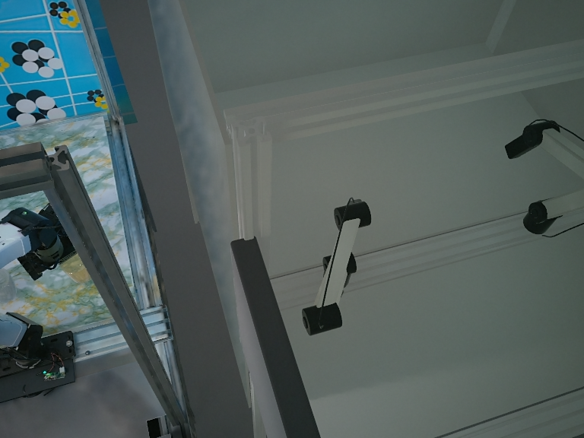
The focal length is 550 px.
Q: distance between pixel column 25, row 177 and pixel column 52, row 345 (cm)? Digits only.

101

Between pixel column 77, row 92 and pixel column 32, row 182, what's the distance (cm)? Digits only.

136

Depth reading at pixel column 32, row 182 (cm)? Digits only.

47

What is the depth value of pixel column 8, row 315 (cm)? Digits only.

120

From the camera's point of view, is pixel column 52, row 345 or pixel column 7, row 82 farther away?

pixel column 7, row 82

Which sits closer to the camera, pixel column 29, row 401 or pixel column 77, row 92, in this frame?

pixel column 29, row 401

